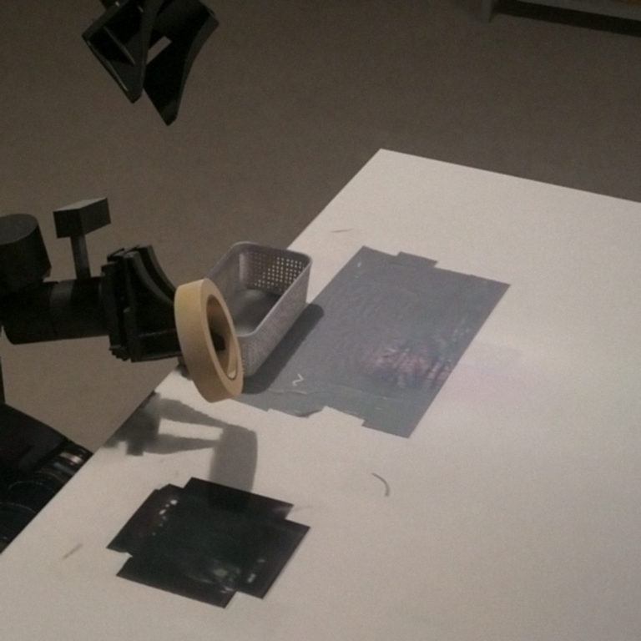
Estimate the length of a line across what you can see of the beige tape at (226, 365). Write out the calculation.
Real size ≈ 10.8 cm
Edges: (193, 282), (223, 399)
Apparent size = sqrt((223 - 193)^2 + (399 - 282)^2) = 121 px
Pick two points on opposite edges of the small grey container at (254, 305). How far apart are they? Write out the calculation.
Real size ≈ 10.6 cm
Edges: (211, 267), (290, 328)
Apparent size = sqrt((290 - 211)^2 + (328 - 267)^2) = 100 px
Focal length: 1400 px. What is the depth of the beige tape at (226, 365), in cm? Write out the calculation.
Distance from the camera = focal length * real size / apparent size = 1400 * 10.8 / 121 = 125.0 cm
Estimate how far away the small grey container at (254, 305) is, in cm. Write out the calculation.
Distance from the camera = focal length * real size / apparent size = 1400 * 10.6 / 100 = 148.4 cm
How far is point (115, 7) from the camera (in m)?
1.34
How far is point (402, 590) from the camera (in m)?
1.17
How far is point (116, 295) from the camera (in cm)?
129.1
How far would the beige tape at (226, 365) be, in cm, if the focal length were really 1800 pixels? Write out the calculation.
Distance from the camera = focal length * real size / apparent size = 1800 * 10.8 / 121 = 160.7 cm
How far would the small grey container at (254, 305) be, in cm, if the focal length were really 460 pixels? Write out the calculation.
Distance from the camera = focal length * real size / apparent size = 460 * 10.6 / 100 = 48.8 cm
